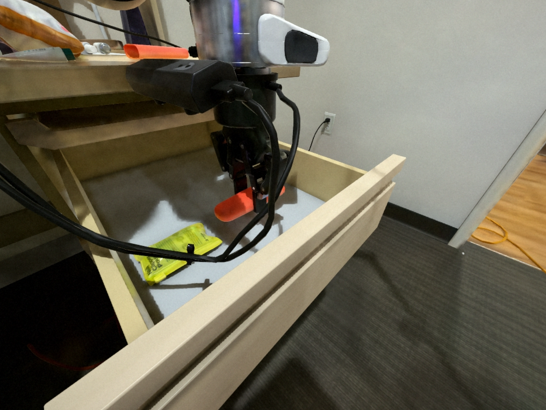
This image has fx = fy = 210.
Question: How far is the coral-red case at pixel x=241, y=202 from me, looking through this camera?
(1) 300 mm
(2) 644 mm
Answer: 1

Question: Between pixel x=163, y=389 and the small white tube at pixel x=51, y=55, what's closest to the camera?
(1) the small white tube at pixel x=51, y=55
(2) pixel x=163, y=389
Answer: 2

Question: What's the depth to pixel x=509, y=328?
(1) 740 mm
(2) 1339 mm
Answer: 1

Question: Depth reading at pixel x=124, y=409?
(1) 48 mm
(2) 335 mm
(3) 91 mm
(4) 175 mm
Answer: 3

